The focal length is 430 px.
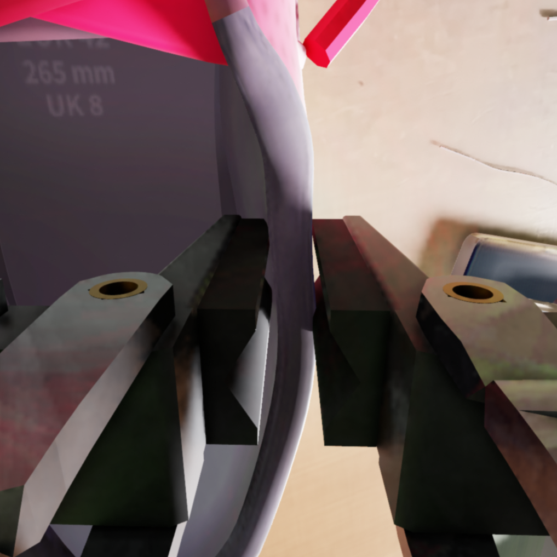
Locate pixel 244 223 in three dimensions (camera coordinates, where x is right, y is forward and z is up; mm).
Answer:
(-8, 100, 13)

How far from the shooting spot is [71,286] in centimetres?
13.1

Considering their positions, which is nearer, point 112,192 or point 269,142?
point 269,142

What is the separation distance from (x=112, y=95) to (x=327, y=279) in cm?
9.0

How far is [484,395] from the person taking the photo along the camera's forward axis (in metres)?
0.03

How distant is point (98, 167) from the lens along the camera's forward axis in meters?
0.12

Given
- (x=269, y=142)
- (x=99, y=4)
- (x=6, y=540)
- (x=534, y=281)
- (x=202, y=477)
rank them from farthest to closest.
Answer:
(x=534, y=281) → (x=202, y=477) → (x=269, y=142) → (x=99, y=4) → (x=6, y=540)

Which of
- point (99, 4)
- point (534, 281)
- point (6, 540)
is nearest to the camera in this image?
point (6, 540)

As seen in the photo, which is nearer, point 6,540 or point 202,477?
point 6,540

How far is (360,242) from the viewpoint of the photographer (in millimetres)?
82

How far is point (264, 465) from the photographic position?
0.306ft

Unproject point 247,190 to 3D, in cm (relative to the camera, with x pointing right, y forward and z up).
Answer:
(-0.9, 12.2, 2.5)

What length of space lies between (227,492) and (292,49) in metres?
0.10

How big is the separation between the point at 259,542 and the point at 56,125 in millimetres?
113

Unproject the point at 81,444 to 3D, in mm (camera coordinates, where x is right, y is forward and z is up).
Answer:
(-13, 28, -11)

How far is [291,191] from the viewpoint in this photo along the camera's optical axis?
0.08 meters

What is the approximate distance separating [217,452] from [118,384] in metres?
0.10

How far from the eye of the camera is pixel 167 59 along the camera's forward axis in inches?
4.72

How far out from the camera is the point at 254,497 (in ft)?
0.30

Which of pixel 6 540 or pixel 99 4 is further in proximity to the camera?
pixel 99 4

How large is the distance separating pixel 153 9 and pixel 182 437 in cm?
4.6

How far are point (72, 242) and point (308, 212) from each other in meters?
0.08

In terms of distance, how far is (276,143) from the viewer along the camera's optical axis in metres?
0.06
